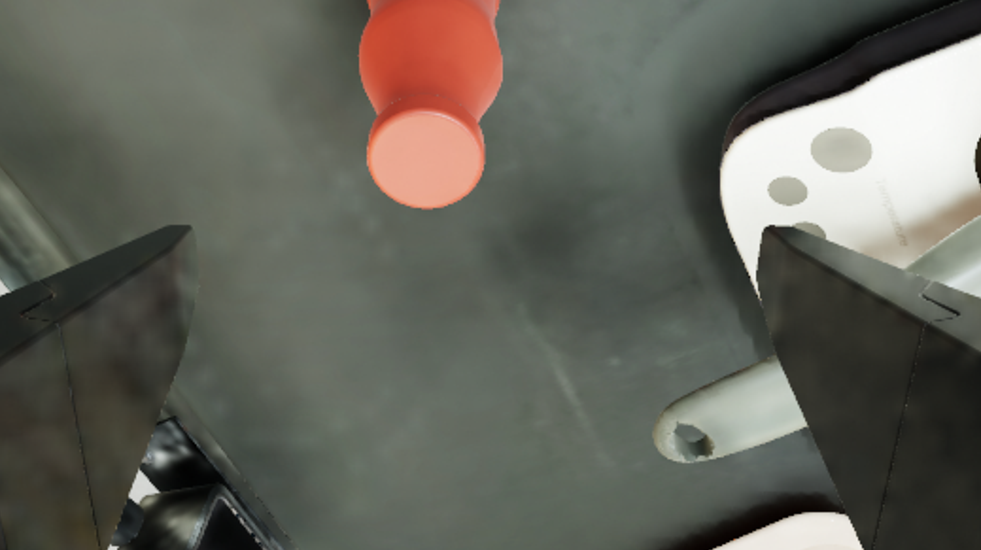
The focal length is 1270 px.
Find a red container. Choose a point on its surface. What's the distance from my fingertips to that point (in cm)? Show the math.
Where the fingertips would meet: pixel (478, 245), depth ≈ 19.7 cm
Red container: pixel (414, 138), depth ≈ 22.3 cm
Forward = object depth - fingertip depth = 22.3 - 19.7 = 2.6 cm
Right of the fingertips ≈ -1.0 cm
Down from the fingertips ≈ -1.7 cm
Straight-line distance = sqrt(forward^2 + right^2 + down^2) = sqrt(2.6^2 + (-1.0)^2 + (-1.7)^2) = 3.3 cm
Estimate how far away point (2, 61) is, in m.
0.298
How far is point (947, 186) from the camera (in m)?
0.279
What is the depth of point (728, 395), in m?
0.268
